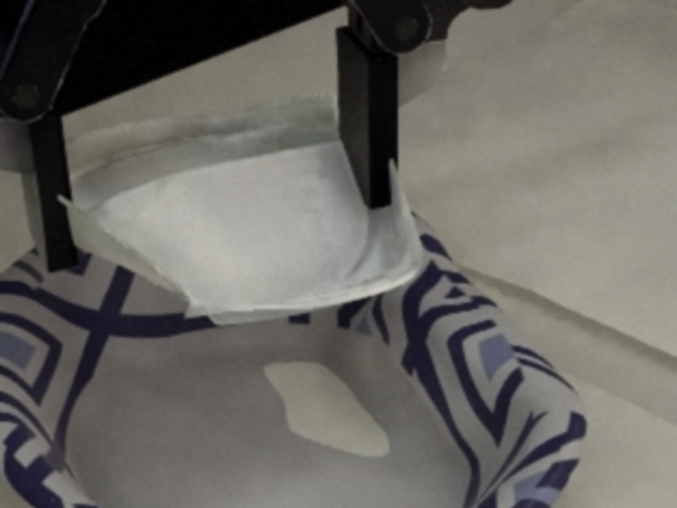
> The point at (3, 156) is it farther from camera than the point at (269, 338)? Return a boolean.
False
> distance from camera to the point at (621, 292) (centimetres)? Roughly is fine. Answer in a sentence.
From the viewpoint of this photo, the point at (621, 292) is 50 centimeters away.
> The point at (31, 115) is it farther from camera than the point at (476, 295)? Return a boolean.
False
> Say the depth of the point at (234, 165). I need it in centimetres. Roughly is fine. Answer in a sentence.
The distance between the lens and the point at (234, 165) is 39 centimeters.
